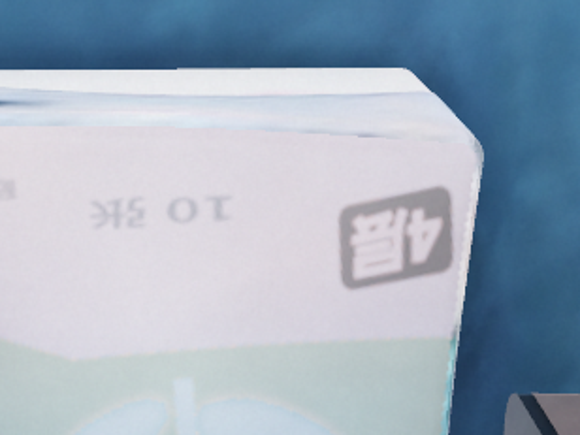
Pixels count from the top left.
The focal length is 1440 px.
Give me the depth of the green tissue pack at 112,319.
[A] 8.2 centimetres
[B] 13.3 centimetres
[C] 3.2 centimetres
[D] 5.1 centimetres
B
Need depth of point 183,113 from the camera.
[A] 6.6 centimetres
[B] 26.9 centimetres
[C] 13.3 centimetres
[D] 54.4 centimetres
C
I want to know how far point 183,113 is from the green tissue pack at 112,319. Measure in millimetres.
20 millimetres
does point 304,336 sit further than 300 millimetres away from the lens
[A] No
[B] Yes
A
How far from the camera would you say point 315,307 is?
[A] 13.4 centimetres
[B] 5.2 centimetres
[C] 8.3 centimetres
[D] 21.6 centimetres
A
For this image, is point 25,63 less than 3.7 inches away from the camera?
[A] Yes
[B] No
B
